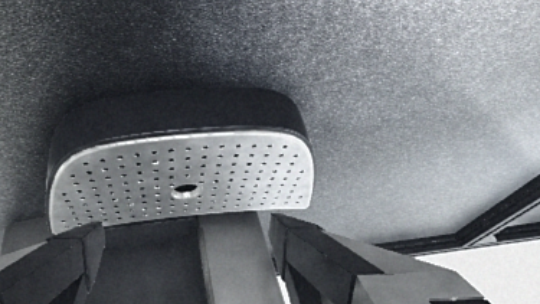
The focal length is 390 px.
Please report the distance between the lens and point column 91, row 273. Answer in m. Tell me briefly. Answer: The depth of point column 91, row 273 is 0.133 meters.
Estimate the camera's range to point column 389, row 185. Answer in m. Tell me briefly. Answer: Point column 389, row 185 lies at roughly 0.386 meters from the camera.
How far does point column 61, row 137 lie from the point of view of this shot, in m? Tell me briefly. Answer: Along the camera's viewing axis, point column 61, row 137 is 0.196 meters out.
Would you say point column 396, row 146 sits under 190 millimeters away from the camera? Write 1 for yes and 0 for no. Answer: 0
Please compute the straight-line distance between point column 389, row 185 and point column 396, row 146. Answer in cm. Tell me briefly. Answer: Measured point to point, point column 389, row 185 and point column 396, row 146 are 7.0 centimeters apart.
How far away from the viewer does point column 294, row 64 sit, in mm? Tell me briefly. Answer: The depth of point column 294, row 64 is 220 millimeters.
